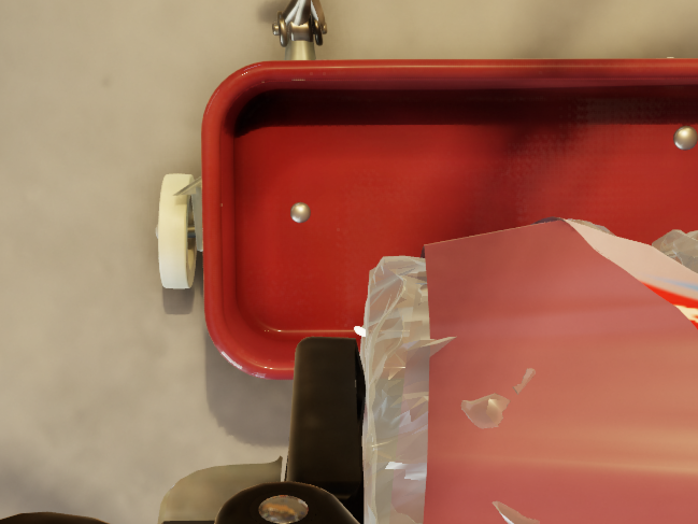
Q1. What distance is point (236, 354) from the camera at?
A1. Roughly 22.4 cm.

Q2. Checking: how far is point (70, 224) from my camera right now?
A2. Depth: 26.5 cm.

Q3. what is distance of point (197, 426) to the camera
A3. Estimated at 27.1 cm.

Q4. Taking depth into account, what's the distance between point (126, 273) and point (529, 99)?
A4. About 8.2 cm.

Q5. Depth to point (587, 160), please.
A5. Point (587, 160) sits about 24.0 cm away.

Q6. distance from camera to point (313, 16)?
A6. About 23.9 cm.

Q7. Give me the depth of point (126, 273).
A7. About 26.7 cm from the camera.

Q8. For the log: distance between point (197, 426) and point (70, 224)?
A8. Straight line: 4.5 cm.

